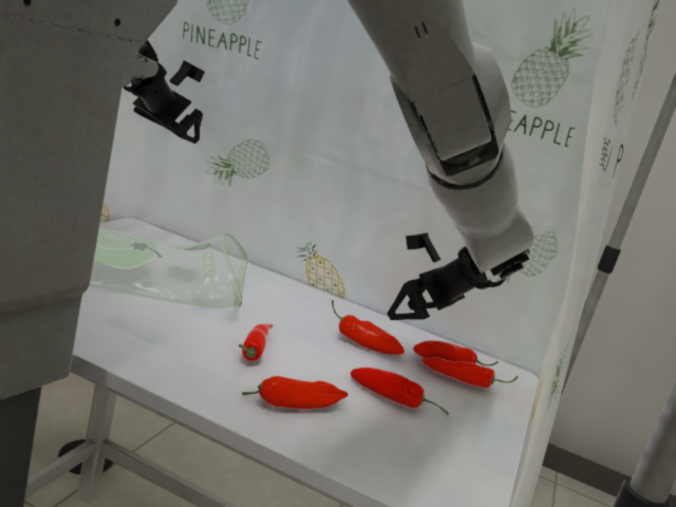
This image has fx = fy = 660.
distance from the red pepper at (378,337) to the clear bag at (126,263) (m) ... 0.465
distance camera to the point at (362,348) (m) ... 1.212
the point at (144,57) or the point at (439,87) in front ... point at (439,87)
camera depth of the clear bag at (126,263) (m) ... 1.154
